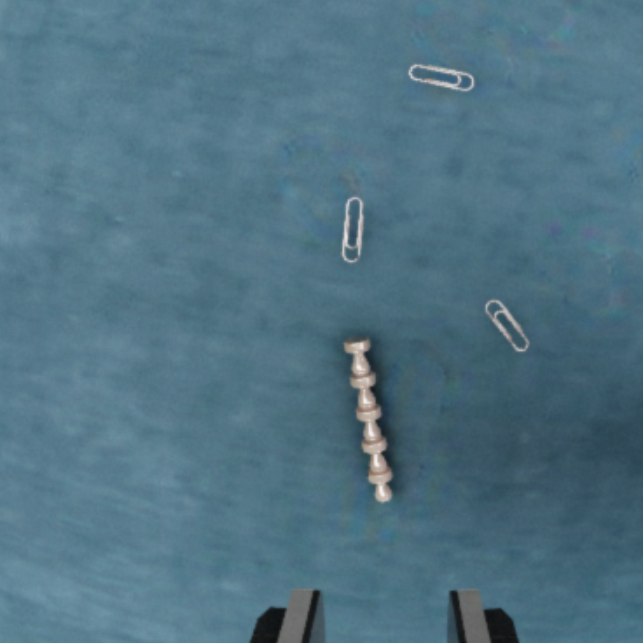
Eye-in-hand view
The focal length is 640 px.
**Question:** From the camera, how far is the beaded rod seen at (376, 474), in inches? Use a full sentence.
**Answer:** The camera sees the beaded rod seen at (376, 474) at a depth of 11.4 inches.

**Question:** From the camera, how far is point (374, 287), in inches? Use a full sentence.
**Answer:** The camera sees point (374, 287) at a depth of 11.0 inches.

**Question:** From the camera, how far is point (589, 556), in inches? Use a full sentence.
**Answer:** The camera sees point (589, 556) at a depth of 11.9 inches.

